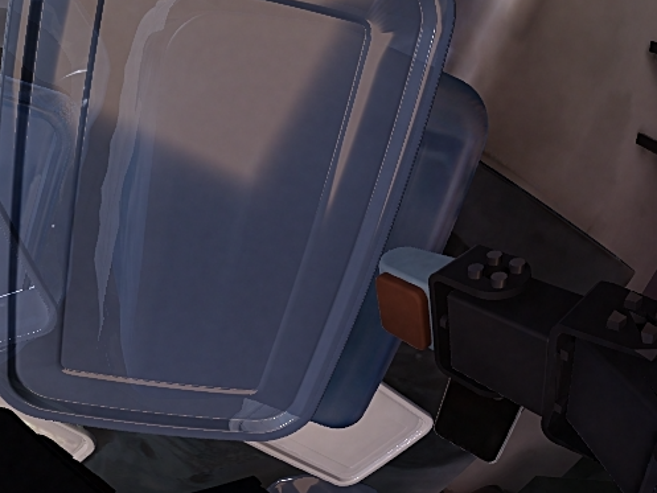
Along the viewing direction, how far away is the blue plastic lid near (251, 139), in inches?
4.9 inches

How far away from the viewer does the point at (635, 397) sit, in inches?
3.3 inches

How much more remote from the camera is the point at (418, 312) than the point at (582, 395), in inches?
1.3 inches

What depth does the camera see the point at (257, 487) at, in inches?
5.6 inches

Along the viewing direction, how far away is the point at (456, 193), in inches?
7.4 inches

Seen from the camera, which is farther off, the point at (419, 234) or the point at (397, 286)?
the point at (419, 234)

